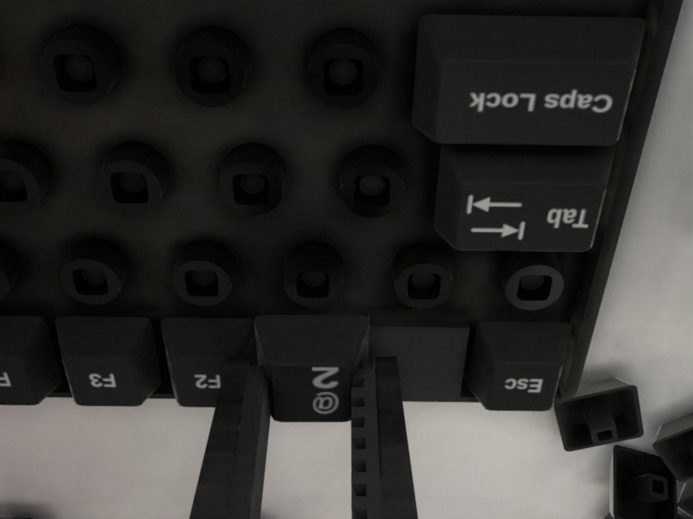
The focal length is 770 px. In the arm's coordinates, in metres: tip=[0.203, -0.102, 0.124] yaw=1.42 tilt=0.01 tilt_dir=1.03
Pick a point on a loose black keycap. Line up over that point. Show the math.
Loose black keycap: pixel (622, 419)
Spot straight below the gripper: (316, 288)
Gap right in the picture ≈ 0.071 m
Gap up in the picture ≈ -0.047 m
Picture right, in the arm's axes = (cos(yaw), sin(yaw)) = (cos(1.42), sin(1.42)) = (0.150, 0.989)
Picture up, in the arm's axes = (-sin(yaw), cos(yaw)) = (-0.989, 0.150)
Move = gap right * picture right + gap up * picture up = 0.071 * (0.150, 0.989) + (-0.047) * (-0.989, 0.150) = (0.057, 0.063) m
Target = tip + move = (0.203, -0.102) + (0.057, 0.063) = (0.260, -0.039) m
Length of the move = sqrt(0.057^2 + 0.063^2) = 0.085 m
Already lined up (within 0.02 m)? 0.085 >= 0.02, so no
